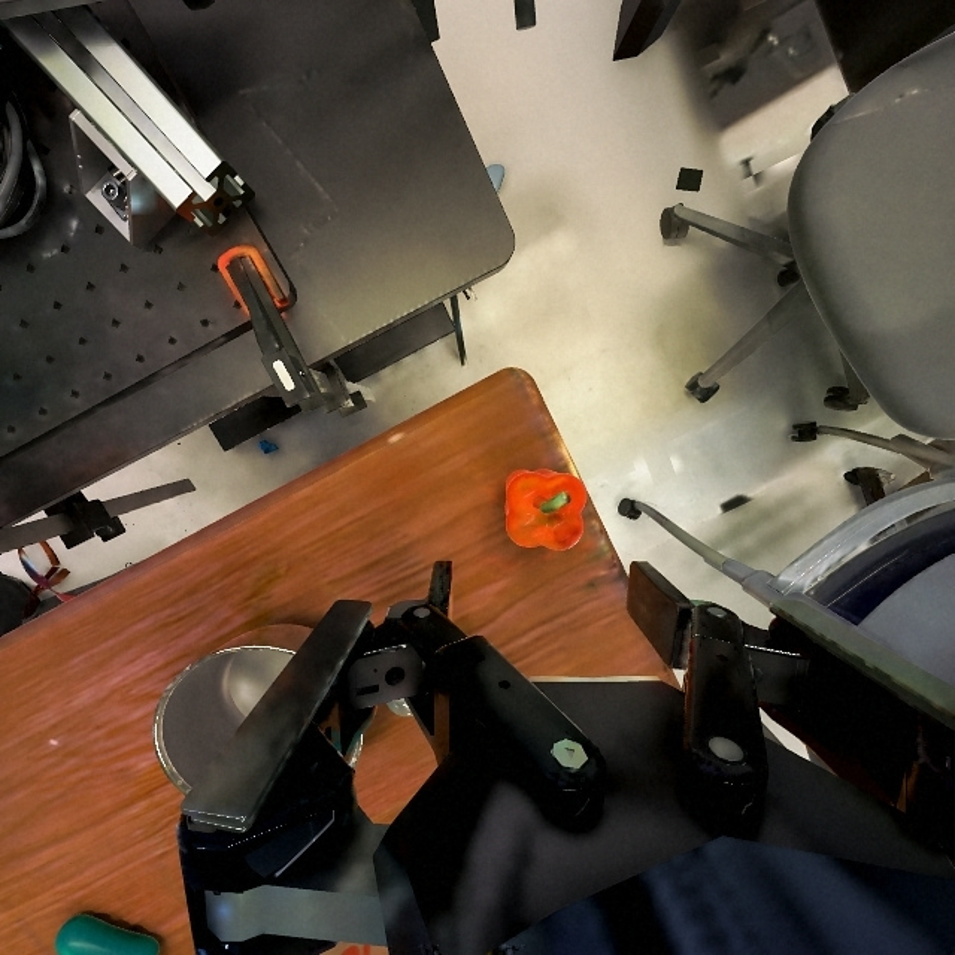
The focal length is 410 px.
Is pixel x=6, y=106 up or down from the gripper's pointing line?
up
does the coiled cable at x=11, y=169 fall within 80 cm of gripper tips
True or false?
true
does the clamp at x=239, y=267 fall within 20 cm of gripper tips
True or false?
false
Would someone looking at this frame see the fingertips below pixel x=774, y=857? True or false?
false
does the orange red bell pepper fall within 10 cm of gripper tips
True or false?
true
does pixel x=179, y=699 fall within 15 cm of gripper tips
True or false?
false
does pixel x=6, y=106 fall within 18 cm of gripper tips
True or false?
false
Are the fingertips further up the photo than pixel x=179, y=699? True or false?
true
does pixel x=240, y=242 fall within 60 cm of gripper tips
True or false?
true
